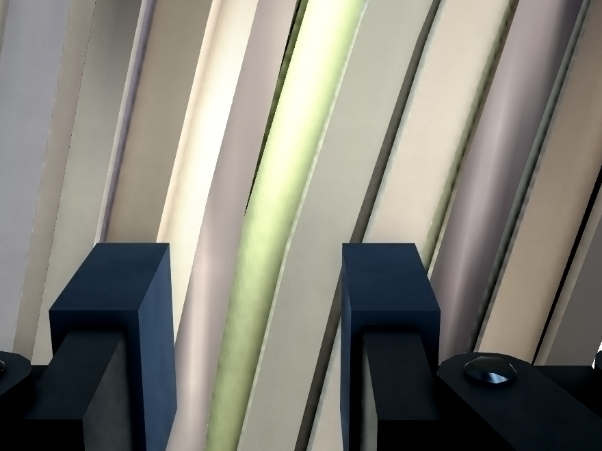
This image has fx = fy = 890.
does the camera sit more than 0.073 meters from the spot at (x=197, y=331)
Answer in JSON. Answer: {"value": true}
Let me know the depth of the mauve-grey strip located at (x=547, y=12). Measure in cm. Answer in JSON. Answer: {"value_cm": 12.2}
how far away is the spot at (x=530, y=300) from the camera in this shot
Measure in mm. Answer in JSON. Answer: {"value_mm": 134}
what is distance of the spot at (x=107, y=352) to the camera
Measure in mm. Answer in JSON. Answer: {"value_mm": 64}
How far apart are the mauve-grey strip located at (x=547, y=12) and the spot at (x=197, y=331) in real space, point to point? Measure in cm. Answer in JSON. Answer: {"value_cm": 6.8}
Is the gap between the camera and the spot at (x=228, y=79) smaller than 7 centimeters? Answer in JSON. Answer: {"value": false}
